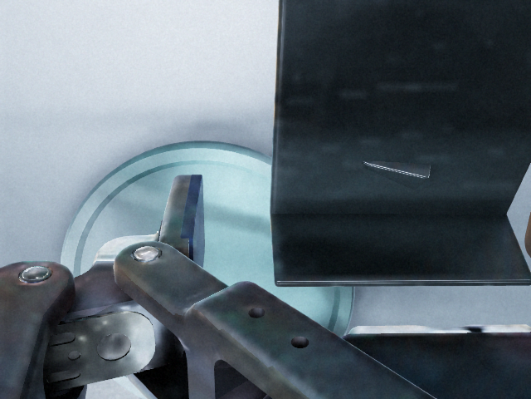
<question>how much sideways and how much vertical for the gripper to target pixel [120, 204]
Use inches. Round it.</question>
<answer>3 in to the left, 1 in down</answer>
<question>Am I, at my fingertips, closer than 3.4 in to pixel [12, 155]? (yes/no)</question>
<answer>No</answer>
<question>Would you say pixel [18, 54] is less than 3 in from the gripper's fingertips? (yes/no)</question>
<answer>No</answer>
